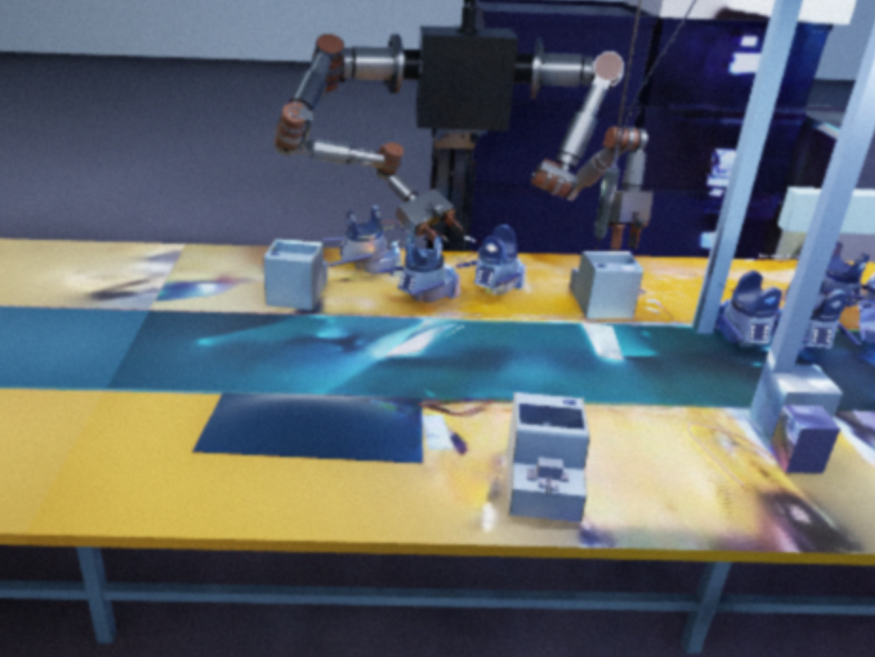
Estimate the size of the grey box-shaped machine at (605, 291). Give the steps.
True span ≈ 18.0 cm
Edge pixels: (605, 251), (605, 318)
Span in the image = 318 − 251 = 67 px
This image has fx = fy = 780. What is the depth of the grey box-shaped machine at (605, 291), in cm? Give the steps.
Depth = focal length × true span / span in the image = 780 × 18.0 / 67 = 209.6 cm
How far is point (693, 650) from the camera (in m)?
2.011
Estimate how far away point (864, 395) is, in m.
1.773
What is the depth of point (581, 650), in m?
2.015
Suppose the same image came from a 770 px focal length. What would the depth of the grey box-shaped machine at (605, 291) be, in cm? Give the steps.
Depth = focal length × true span / span in the image = 770 × 18.0 / 67 = 206.9 cm
